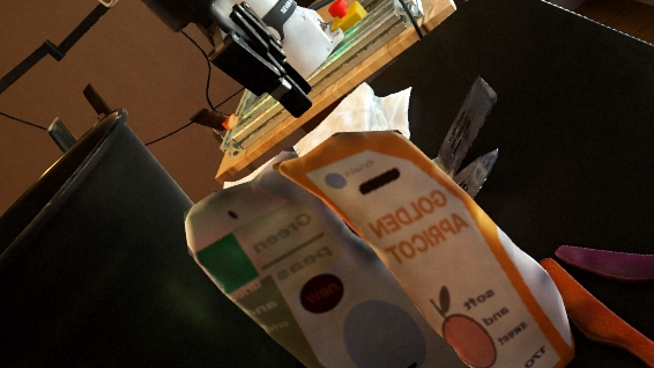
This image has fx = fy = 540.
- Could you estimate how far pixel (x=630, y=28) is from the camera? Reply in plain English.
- About 176.8 cm.
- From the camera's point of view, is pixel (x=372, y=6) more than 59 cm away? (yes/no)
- Yes
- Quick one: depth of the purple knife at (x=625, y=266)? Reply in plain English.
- 34.7 cm.
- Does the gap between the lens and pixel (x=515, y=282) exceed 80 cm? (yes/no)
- No
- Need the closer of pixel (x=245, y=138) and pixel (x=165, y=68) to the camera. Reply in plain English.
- pixel (x=245, y=138)
